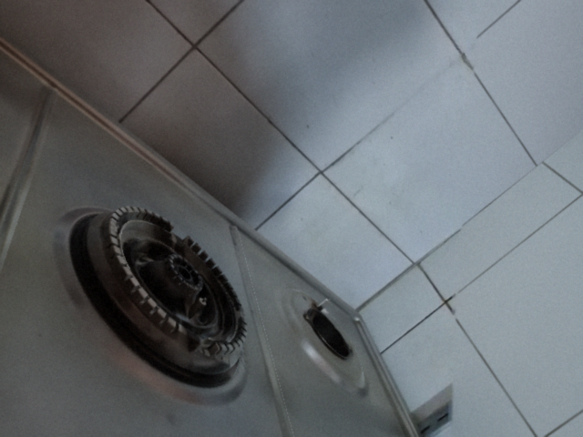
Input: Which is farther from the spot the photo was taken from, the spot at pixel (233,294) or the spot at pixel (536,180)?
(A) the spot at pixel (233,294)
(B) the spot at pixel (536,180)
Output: B
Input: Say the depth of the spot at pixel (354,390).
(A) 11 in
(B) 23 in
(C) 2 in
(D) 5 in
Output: B
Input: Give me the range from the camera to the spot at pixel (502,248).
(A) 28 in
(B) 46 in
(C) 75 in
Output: A
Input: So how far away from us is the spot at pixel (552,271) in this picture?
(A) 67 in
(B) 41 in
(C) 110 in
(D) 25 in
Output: D
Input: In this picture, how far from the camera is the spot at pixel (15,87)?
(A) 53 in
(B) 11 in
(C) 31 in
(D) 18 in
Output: D
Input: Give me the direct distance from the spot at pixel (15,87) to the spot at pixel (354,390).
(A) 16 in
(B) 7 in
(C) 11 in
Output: A
